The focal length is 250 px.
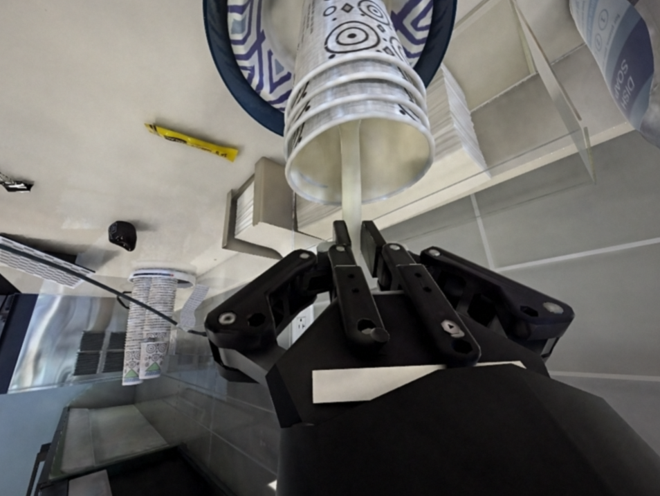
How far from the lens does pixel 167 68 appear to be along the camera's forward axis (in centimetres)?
24.9

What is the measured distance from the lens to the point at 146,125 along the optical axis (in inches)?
11.73

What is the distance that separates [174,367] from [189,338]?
217mm

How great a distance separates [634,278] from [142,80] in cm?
49.8

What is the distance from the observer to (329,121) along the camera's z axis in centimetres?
11.5

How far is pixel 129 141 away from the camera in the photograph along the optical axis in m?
0.334

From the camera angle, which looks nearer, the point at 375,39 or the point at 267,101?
the point at 375,39

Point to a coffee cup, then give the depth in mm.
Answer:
(346, 14), 142 mm

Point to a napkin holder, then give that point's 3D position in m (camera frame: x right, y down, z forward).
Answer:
(275, 185), at (-0.085, -0.096, 0.378)

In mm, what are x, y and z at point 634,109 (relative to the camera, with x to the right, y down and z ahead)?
(210, -96, 180)

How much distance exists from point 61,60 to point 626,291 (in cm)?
55.6

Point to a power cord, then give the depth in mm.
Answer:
(3, 248), 452 mm

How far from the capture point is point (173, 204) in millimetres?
494

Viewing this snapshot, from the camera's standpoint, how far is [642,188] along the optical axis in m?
0.222

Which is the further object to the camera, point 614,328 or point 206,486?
point 206,486

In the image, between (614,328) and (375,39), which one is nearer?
(375,39)

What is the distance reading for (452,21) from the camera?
0.563 feet

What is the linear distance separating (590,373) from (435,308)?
25.1cm

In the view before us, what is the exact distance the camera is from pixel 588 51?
256 mm

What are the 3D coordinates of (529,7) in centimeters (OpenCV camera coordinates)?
(17.4, -21.2, 22.5)
